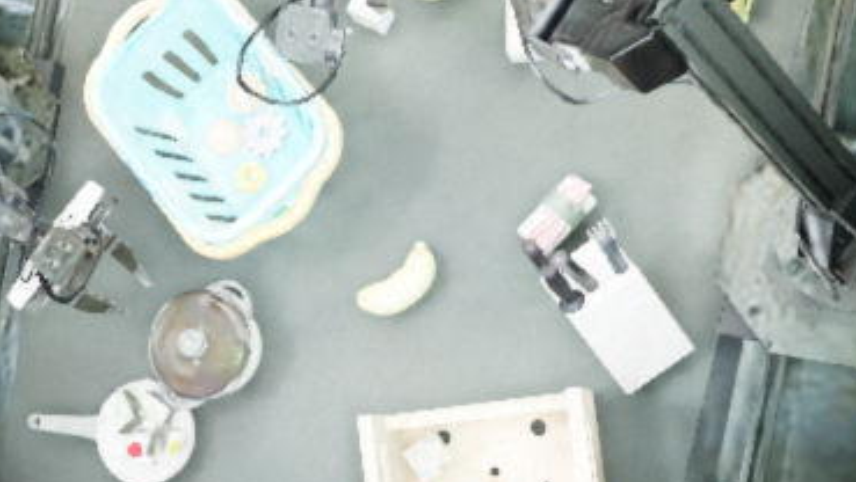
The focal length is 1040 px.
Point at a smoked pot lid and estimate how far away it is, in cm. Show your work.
Location: (200, 334)
Edge pixels: (199, 290), (199, 400)
Apparent size = 400 - 290 = 110 px
Actual size ~ 11.7 cm
Distance = focal length * actual size / apparent size = 1040 * 11.7 / 110 = 110.6 cm
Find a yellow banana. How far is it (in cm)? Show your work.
Location: (402, 293)
Edge pixels: (368, 311), (433, 258)
Apparent size = sqrt((433 - 368)**2 + (311 - 258)**2) = 84 px
Actual size ~ 8.6 cm
Distance = focal length * actual size / apparent size = 1040 * 8.6 / 84 = 106.5 cm
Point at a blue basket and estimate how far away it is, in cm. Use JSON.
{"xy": [214, 5], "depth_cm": 105.6}
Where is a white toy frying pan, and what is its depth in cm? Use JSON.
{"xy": [110, 446], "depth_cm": 119.1}
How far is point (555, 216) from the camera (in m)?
1.02
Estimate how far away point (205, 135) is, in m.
1.16
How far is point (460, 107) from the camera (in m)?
1.09
